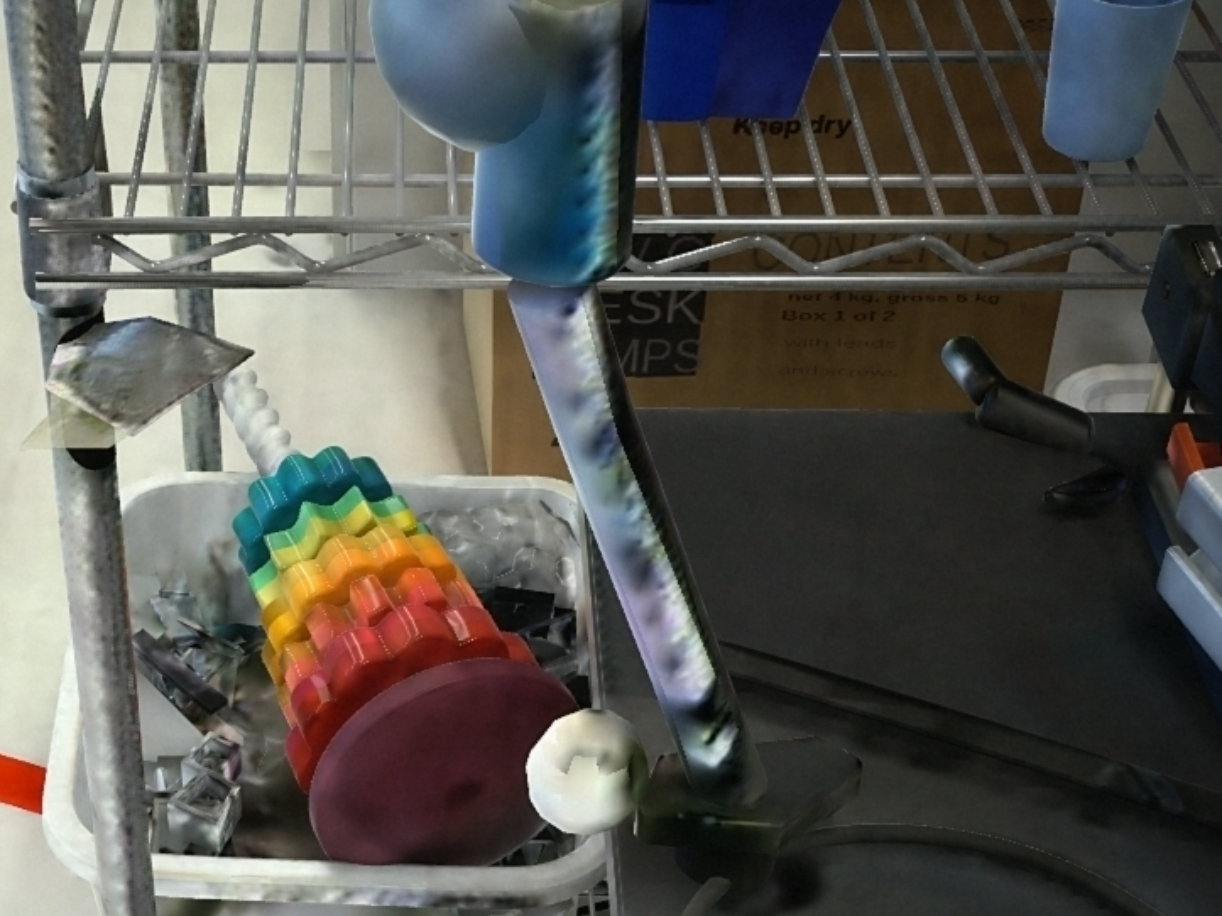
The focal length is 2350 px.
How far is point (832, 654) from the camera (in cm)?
61.6
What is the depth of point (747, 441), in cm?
68.9
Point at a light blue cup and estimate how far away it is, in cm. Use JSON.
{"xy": [1107, 103], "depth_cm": 87.6}
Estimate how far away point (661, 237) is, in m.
1.748
